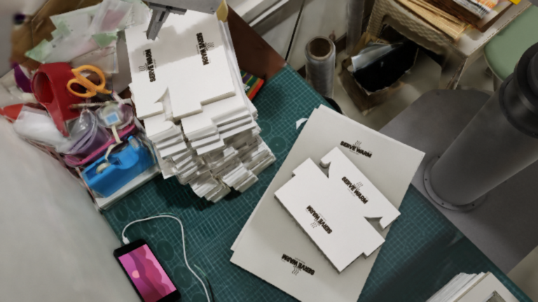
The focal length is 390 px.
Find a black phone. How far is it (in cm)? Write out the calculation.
Position in the image: (150, 269)
Edge pixels: (131, 284), (161, 265)
Size in the image = sqrt((161 - 131)^2 + (284 - 265)^2) = 36 px
Actual size: about 7.7 cm
Depth = focal length * actual size / size in the image = 390 * 7.7 / 36 = 83.4 cm
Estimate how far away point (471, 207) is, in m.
1.198
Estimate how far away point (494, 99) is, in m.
0.765
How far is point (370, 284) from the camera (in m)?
0.807
